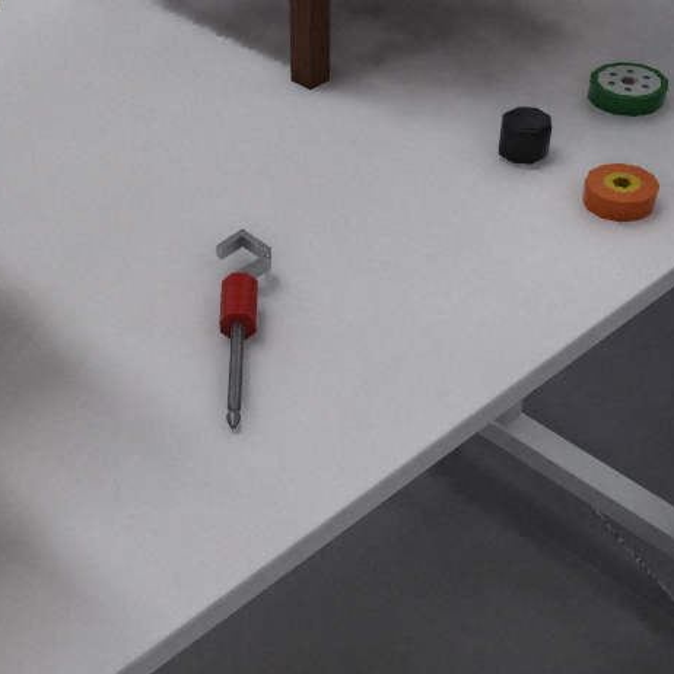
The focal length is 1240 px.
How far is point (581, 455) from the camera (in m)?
1.416
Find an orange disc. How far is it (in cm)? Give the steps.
Pixel: (635, 196)
Opposite edges: (583, 185), (656, 199)
Apparent size = sqrt((656 - 583)^2 + (199 - 185)^2) = 74 px
Real size ≈ 3.0 cm
Depth = focal length * real size / apparent size = 1240 * 3.0 / 74 = 50.3 cm
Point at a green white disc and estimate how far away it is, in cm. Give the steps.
Pixel: (626, 98)
Opposite edges: (588, 89), (667, 89)
Apparent size = 667 - 588 = 79 px
Real size ≈ 3.6 cm
Depth = focal length * real size / apparent size = 1240 * 3.6 / 79 = 56.5 cm
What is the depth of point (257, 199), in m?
0.546
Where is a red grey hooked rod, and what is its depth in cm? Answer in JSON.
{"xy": [232, 321], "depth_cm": 46.8}
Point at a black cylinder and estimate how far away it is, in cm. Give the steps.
Pixel: (533, 137)
Opposite edges: (525, 106), (525, 164)
Apparent size = 164 - 106 = 58 px
Real size ≈ 2.6 cm
Depth = focal length * real size / apparent size = 1240 * 2.6 / 58 = 55.6 cm
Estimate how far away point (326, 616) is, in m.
1.368
